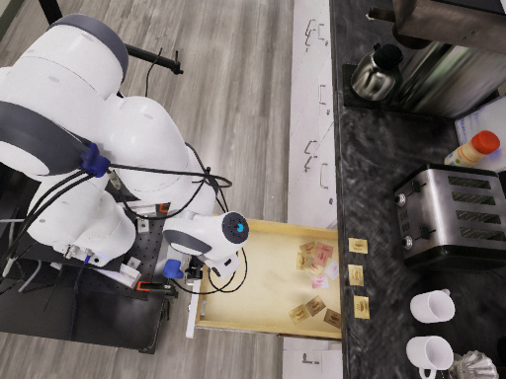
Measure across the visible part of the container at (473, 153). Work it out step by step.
True size ≈ 7.1 cm
Edge pixels: (466, 143), (478, 160)
Size in the image = sqrt((478 - 466)^2 + (160 - 143)^2) = 21 px
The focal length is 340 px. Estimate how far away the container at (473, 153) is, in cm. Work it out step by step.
Distance from the camera = focal length * true size / size in the image = 340 * 7.1 / 21 = 115.0 cm
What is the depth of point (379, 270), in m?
1.012
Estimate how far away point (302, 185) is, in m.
1.639
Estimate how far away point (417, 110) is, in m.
1.274
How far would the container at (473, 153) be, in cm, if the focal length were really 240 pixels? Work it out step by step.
Distance from the camera = focal length * true size / size in the image = 240 * 7.1 / 21 = 81.1 cm
